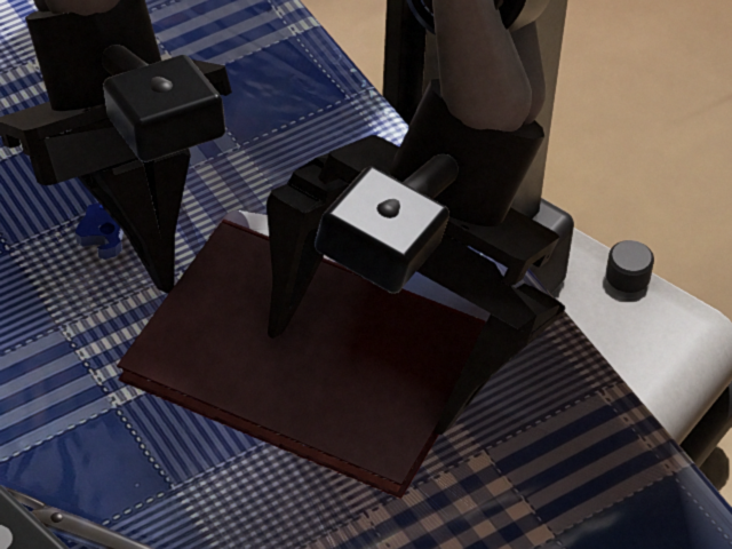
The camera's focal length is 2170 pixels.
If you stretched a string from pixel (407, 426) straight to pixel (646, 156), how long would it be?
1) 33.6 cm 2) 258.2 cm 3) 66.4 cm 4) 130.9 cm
4
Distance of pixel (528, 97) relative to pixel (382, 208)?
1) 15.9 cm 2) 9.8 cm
2
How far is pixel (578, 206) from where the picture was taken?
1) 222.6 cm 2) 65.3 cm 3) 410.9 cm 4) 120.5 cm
1
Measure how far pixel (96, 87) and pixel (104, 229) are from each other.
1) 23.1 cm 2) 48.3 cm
1
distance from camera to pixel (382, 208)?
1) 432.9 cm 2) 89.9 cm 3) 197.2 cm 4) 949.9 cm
2
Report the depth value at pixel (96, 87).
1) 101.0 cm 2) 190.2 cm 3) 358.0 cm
1
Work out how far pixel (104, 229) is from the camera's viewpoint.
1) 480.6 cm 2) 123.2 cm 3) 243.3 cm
2
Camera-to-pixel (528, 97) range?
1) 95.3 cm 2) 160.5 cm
1
